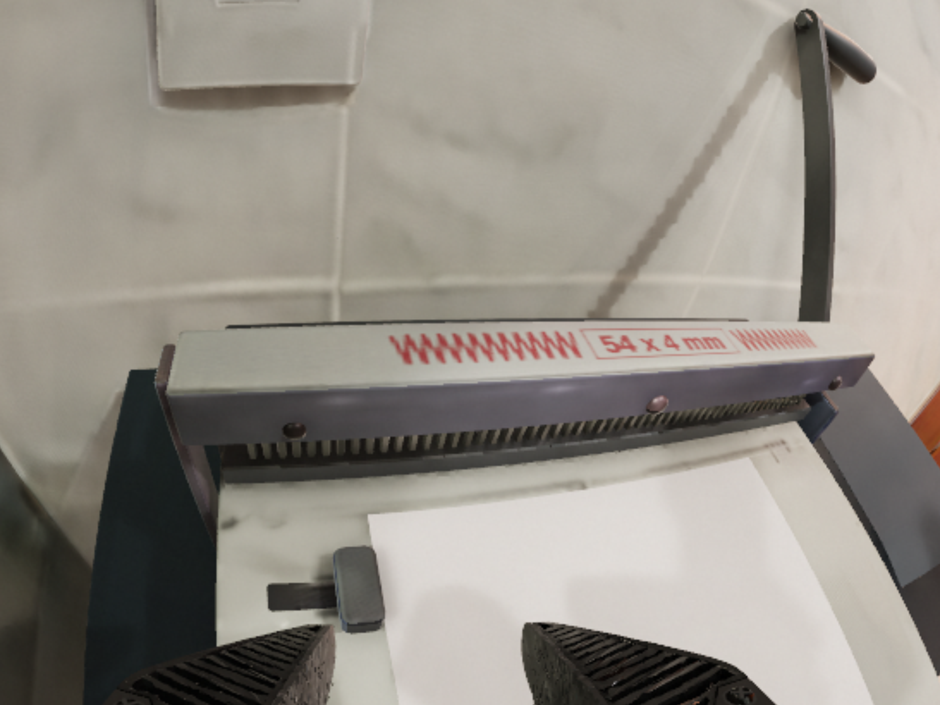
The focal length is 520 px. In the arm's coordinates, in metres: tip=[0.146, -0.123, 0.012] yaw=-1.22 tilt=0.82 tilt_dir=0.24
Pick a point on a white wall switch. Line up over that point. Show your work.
White wall switch: at (298, 57)
Going straight down, the gripper lands at: (400, 689)
Error right in the image: about -0.074 m
Error up in the image: about 0.256 m
Image right, in the arm's axes = (cos(yaw), sin(yaw)) = (cos(-1.22), sin(-1.22)) = (0.344, -0.939)
Image up, in the arm's axes = (-sin(yaw), cos(yaw)) = (0.939, 0.344)
Move = error right * image right + error up * image up = -0.074 * (0.344, -0.939) + 0.256 * (0.939, 0.344) = (0.215, 0.158) m
Target = tip + move = (0.146, -0.123) + (0.215, 0.158) = (0.361, 0.035) m
Distance to move = sqrt(0.215^2 + 0.158^2) = 0.267 m
Lined up before moving (within 0.02 m)? 0.267 >= 0.02, so no
